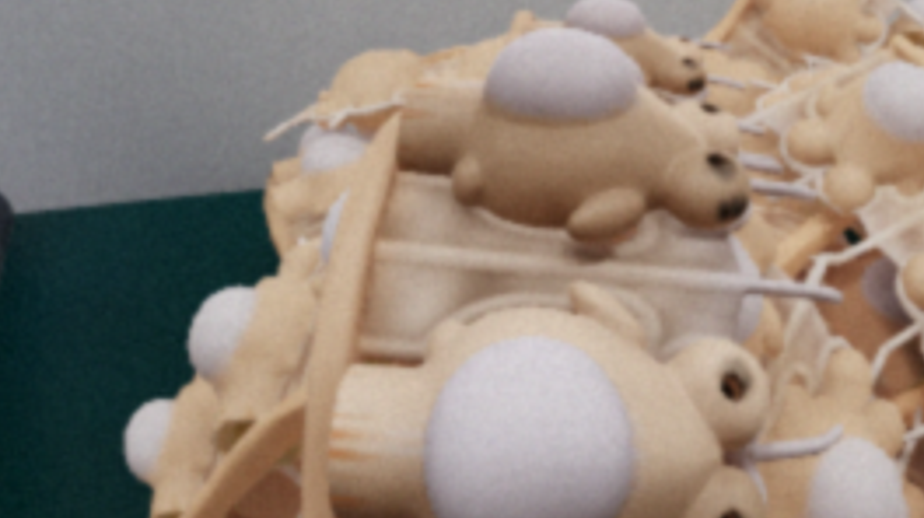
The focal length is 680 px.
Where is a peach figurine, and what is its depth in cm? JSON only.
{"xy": [533, 148], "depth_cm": 7.6}
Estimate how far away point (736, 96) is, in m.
0.194
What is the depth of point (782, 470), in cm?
9.0
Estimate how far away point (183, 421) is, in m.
0.129
